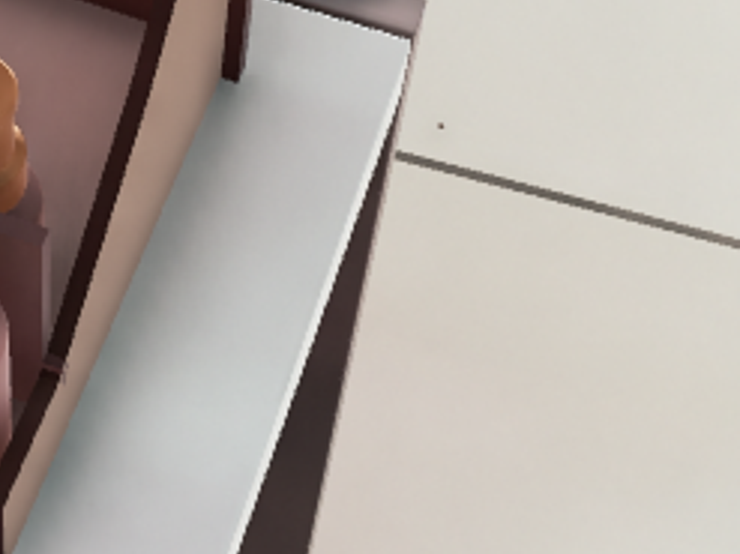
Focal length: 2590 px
Operator: How far into the scene is the spot at pixel (561, 64), counting from the camera?
Robot: 1.42 m.
Operator: Need to know if the spot at pixel (723, 540) is further from the camera than the spot at pixel (301, 411). Answer yes or no.
Robot: Yes.
Operator: How far off is the spot at pixel (561, 64) from the spot at pixel (546, 414)?
Robot: 0.22 m.
Operator: Is the spot at pixel (355, 306) or the spot at pixel (552, 25) the nearer one?
Robot: The spot at pixel (355, 306).
Operator: Could you work out the distance between the spot at pixel (88, 103) and the spot at pixel (301, 411)?
Robot: 0.15 m.
